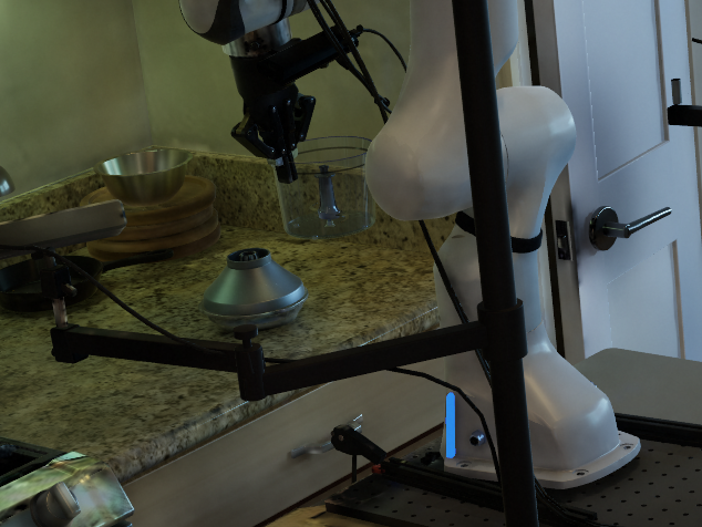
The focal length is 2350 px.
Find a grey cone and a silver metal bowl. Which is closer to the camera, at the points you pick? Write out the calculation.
Grey cone: pixel (251, 287), depth ≈ 291.3 cm
Silver metal bowl: pixel (157, 177), depth ≈ 321.8 cm
Depths: 291.3 < 321.8
Closer: grey cone
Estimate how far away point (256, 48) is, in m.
2.843
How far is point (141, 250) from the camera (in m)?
3.237
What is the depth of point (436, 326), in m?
3.007
